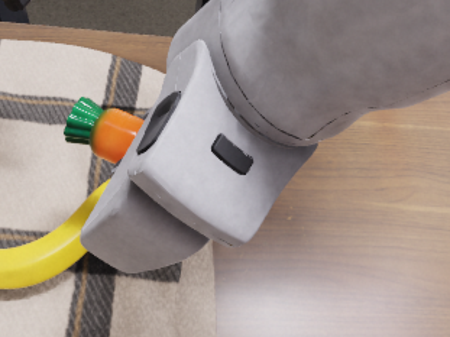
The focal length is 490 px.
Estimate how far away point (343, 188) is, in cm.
52.3
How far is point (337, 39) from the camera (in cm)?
16.6
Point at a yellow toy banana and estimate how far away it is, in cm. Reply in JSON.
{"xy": [32, 262], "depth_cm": 40.9}
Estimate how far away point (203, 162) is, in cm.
21.1
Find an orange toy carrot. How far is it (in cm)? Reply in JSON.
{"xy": [93, 125], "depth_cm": 34.9}
